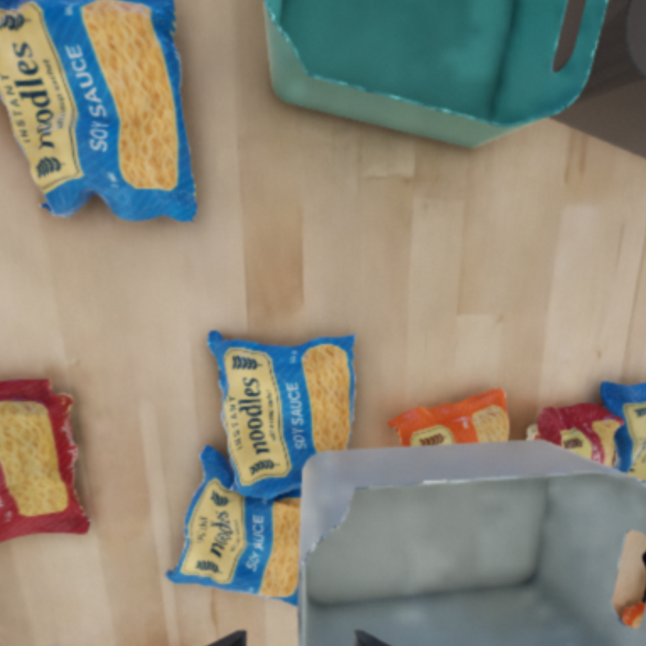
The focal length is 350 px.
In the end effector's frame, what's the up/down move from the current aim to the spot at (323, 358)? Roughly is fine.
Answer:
14 centimeters up in the tool frame.
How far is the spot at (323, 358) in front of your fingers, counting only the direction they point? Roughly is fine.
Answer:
9 centimeters in the pointing direction.
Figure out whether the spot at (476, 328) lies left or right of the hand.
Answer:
Right!
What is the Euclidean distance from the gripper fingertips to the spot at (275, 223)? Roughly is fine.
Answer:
Close to 27 centimeters.
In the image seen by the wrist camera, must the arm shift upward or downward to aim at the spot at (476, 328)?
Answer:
It has to go up to point at the spot at (476, 328).
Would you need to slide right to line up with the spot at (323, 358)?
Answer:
yes
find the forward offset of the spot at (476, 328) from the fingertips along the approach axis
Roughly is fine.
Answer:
Roughly 14 centimeters ahead of the tips.
